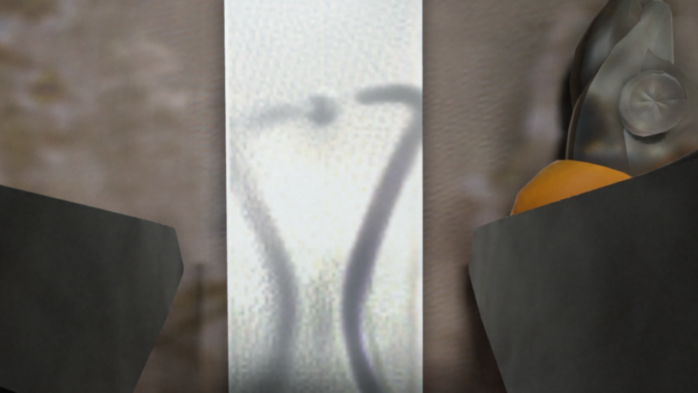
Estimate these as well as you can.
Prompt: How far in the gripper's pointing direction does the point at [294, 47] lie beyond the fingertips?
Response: 0.033 metres.

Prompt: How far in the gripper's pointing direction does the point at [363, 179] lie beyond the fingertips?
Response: 0.018 metres.

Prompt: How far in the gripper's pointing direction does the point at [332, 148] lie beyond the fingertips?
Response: 0.021 metres.

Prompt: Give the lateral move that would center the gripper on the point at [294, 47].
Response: 0.007 metres left.

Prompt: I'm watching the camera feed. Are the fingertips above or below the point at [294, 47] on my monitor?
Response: Below.

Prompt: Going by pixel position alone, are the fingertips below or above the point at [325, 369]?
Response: Above.

